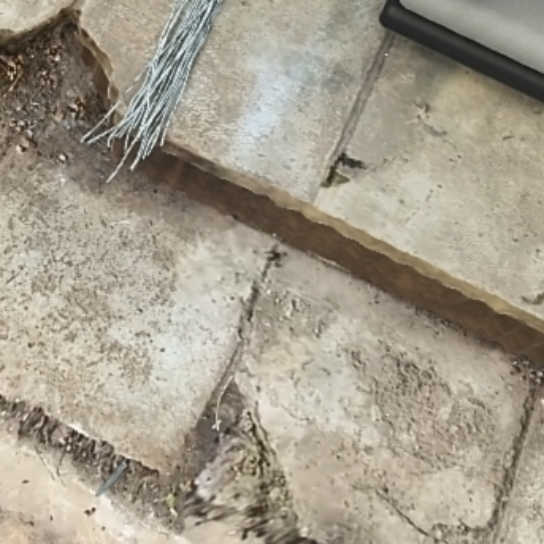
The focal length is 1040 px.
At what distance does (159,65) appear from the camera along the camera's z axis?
206.2 centimetres

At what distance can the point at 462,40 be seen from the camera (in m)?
2.146

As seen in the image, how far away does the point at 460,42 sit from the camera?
84.51 inches

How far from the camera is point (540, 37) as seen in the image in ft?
6.857
